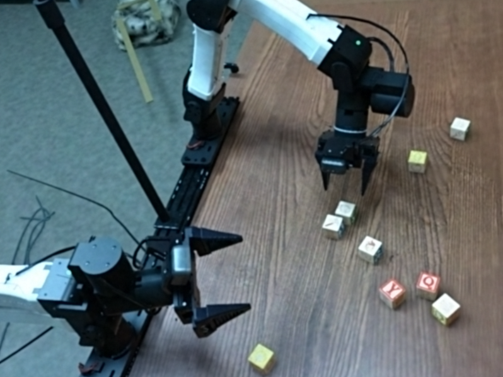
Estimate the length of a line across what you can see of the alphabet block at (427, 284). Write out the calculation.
True size ≈ 4.1 cm
Opposite edges: (424, 298), (431, 274)
Apparent size = √((431 - 424)² + (298 - 274)²) = 25 px
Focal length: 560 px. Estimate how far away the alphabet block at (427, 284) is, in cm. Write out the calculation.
Depth = focal length × true size / apparent size = 560 × 4.1 / 25 = 91.8 cm
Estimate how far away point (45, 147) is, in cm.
255.5
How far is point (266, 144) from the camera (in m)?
1.243
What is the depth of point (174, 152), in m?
2.371
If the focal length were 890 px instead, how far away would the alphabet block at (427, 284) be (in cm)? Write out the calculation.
Depth = focal length × true size / apparent size = 890 × 4.1 / 25 = 146.0 cm
